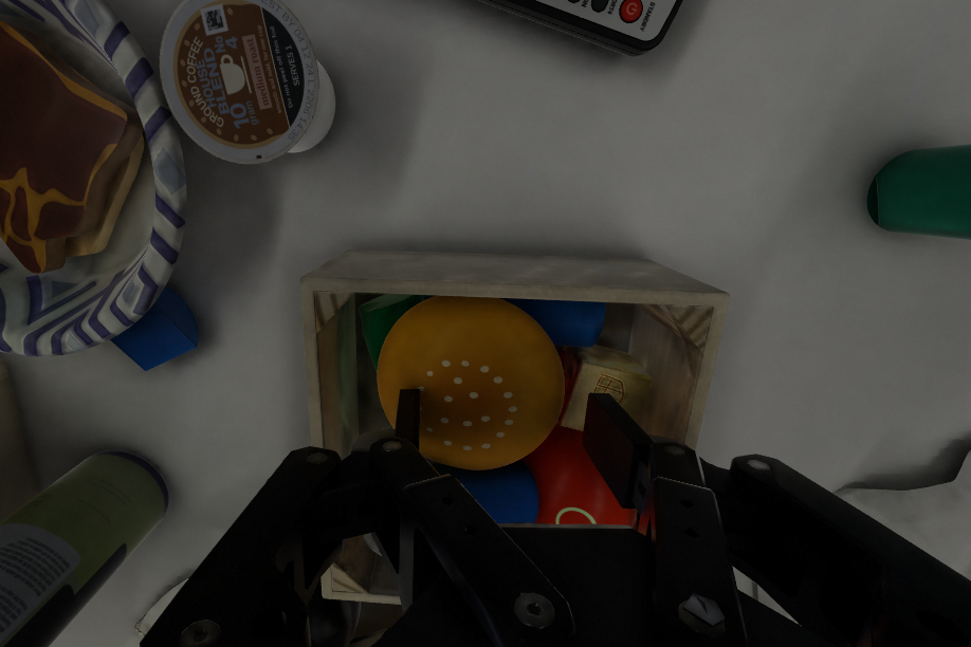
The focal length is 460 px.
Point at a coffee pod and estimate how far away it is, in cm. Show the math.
Position in the image: (271, 106)
Endpoints: (160, 78), (328, 78)
Span in pixels = 328 − 160 = 168 px
Real span ≈ 5.5 cm
Distance = focal length × real span / span in pixels = 460 × 5.5 / 168 = 15.1 cm
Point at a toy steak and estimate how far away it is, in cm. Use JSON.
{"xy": [22, 148], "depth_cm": 17.8}
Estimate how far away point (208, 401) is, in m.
0.23
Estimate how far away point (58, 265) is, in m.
0.20
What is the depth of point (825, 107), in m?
0.17
